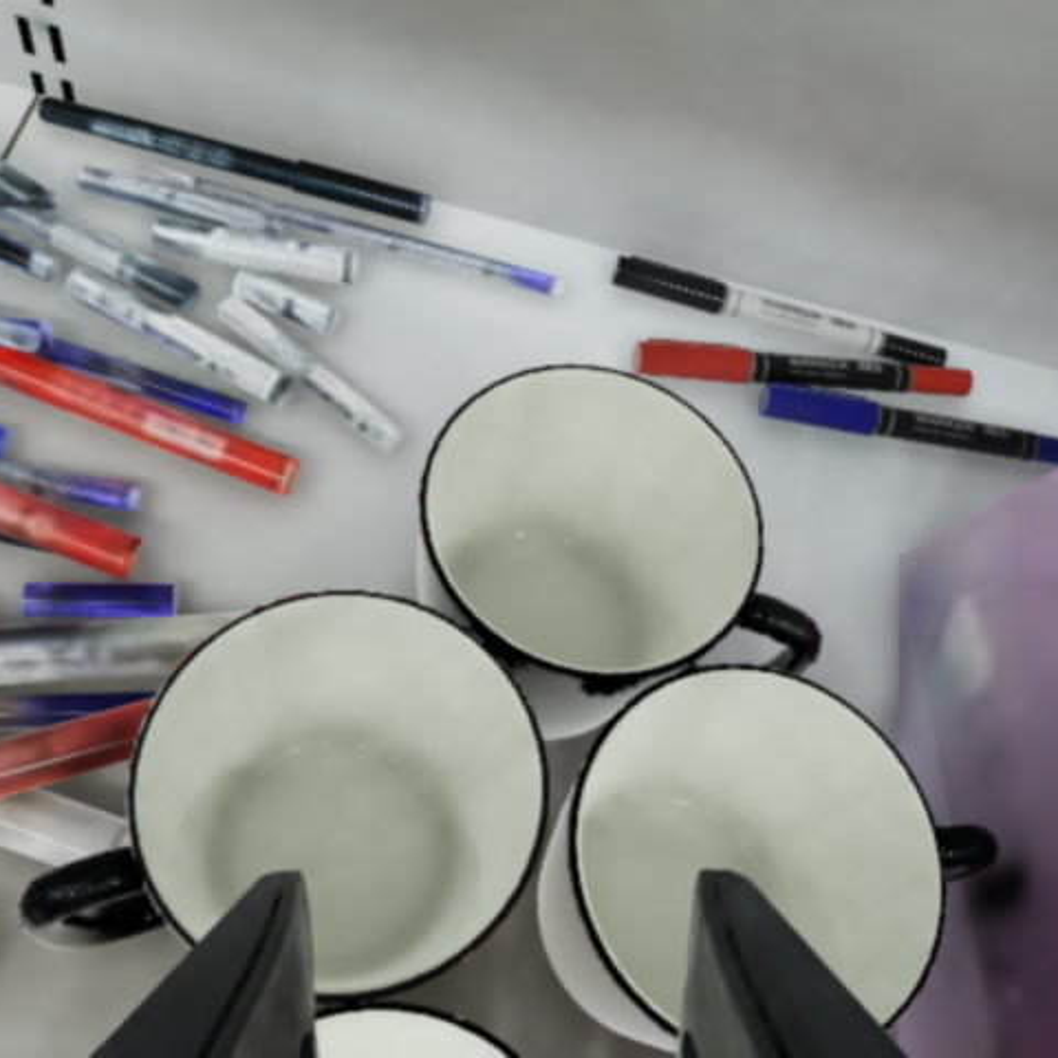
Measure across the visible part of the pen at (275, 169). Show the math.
Actual size ~ 14.8 cm
Edges: (40, 105), (429, 211)
Apparent size = sqrt((429 - 40)**2 + (211 - 105)**2) = 403 px
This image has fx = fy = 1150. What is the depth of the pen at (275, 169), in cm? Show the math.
Depth = focal length * actual size / apparent size = 1150 * 14.8 / 403 = 42.2 cm
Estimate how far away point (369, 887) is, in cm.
32.8
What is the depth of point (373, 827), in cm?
33.6
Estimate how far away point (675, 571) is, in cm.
35.9
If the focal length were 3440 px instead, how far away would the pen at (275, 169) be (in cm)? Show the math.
Depth = focal length * actual size / apparent size = 3440 * 14.8 / 403 = 126.3 cm
